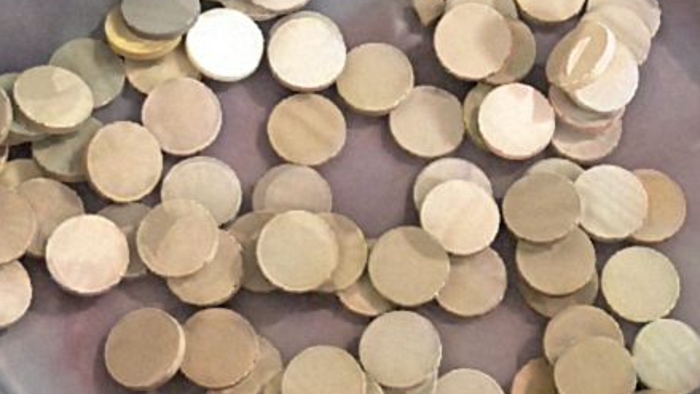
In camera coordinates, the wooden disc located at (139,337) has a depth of 720 mm.
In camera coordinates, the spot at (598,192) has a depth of 751 mm.
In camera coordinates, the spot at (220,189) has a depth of 750 mm.
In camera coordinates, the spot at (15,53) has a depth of 761 mm.
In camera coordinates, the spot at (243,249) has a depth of 737 mm.
